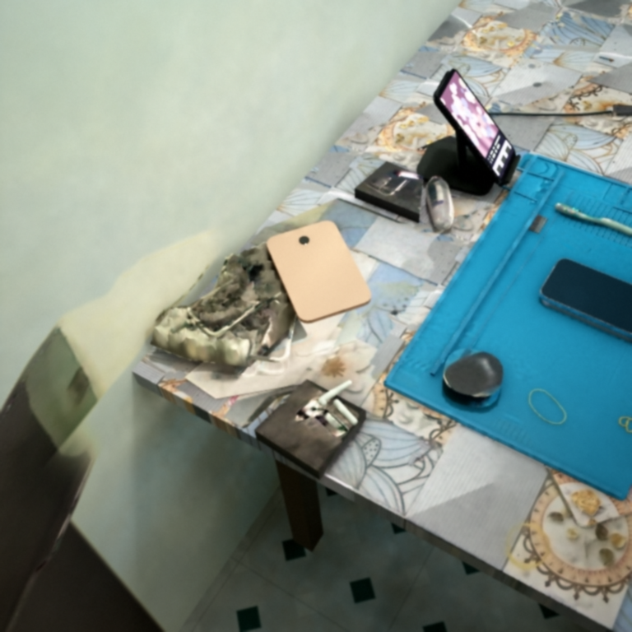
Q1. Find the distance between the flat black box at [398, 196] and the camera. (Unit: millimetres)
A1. ~1054 millimetres

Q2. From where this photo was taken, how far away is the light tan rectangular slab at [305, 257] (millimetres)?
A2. ~935 millimetres

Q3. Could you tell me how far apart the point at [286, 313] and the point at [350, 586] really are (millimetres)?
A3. ~775 millimetres

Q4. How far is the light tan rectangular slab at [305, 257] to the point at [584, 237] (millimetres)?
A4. ~388 millimetres

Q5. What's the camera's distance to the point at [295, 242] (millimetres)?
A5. ~950 millimetres

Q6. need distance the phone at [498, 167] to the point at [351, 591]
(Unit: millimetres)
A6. ~884 millimetres

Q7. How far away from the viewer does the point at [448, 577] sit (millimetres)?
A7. ~1462 millimetres

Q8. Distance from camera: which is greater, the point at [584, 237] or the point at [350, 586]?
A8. The point at [350, 586]

